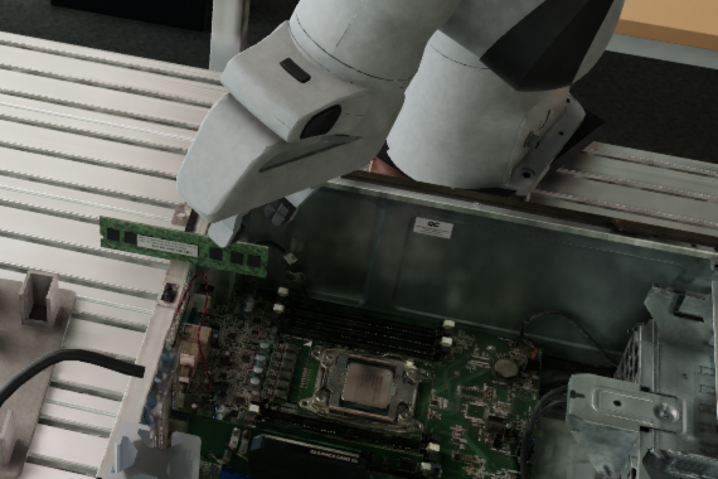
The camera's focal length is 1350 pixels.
Question: width of the cpu?
[a] 9.5 centimetres [b] 18.8 centimetres [c] 4.8 centimetres [d] 37.1 centimetres
Answer: c

Question: Tell me how far into the scene the graphics card sits, measured from the camera.
[a] 100.6 centimetres [b] 160.0 centimetres
Answer: a

